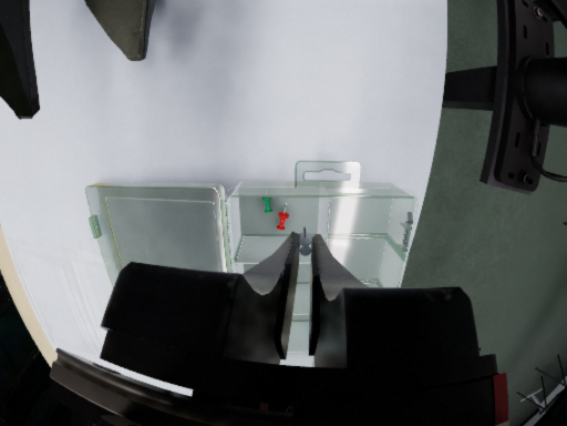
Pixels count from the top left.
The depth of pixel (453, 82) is 0.27m.
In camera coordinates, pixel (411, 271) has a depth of 0.99m.
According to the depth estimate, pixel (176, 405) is 0.03m from the camera.
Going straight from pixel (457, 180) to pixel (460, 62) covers 0.44m.
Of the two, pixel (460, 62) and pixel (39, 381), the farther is pixel (39, 381).
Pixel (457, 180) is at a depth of 0.85m.
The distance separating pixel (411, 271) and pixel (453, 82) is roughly 0.88m.
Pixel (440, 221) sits 0.91m from the camera.
